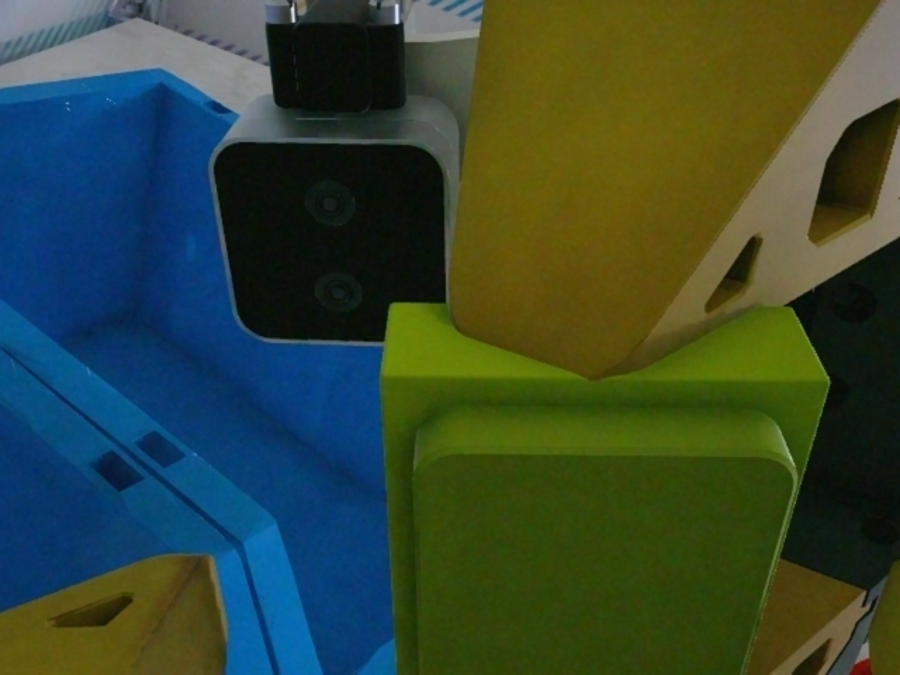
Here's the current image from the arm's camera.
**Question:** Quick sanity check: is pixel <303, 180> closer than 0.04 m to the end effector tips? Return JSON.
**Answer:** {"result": false}

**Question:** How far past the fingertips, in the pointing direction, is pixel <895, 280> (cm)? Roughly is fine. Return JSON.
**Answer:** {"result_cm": 5}

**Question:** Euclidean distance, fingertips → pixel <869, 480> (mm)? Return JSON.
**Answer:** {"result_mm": 80}

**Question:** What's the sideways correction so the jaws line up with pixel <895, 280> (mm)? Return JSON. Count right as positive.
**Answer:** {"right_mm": 52}

